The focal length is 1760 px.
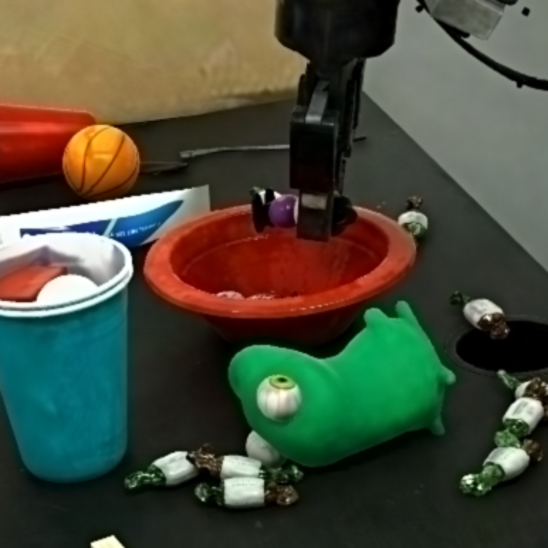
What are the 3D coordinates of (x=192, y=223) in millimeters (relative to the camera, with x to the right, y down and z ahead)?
(-56, -35, 1205)

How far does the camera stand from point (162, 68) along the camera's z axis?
62.19 inches

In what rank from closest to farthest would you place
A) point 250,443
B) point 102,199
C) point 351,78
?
point 250,443 → point 351,78 → point 102,199

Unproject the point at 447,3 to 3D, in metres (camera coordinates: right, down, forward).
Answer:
(0.099, -0.154, 1.003)

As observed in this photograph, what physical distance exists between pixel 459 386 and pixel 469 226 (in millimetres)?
244

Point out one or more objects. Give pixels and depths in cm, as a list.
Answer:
- green toy (327,430): 97.3 cm
- wrapped candies (250,494): 96.1 cm
- blue cup (81,433): 98.8 cm

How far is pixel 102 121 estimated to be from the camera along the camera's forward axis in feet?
5.040

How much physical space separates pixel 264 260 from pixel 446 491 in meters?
0.298

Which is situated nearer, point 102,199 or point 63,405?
point 63,405

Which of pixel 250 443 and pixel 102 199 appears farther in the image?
pixel 102 199

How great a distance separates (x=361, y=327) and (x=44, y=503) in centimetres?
26.9

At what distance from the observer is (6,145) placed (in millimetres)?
1409

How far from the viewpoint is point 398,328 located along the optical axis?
102.0 cm

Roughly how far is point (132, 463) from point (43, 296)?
12.3cm

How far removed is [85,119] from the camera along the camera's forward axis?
1.439m

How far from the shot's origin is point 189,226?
1.201 m

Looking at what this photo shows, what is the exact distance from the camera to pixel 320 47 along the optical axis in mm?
1051

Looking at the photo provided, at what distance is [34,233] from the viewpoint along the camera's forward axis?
1.282 metres
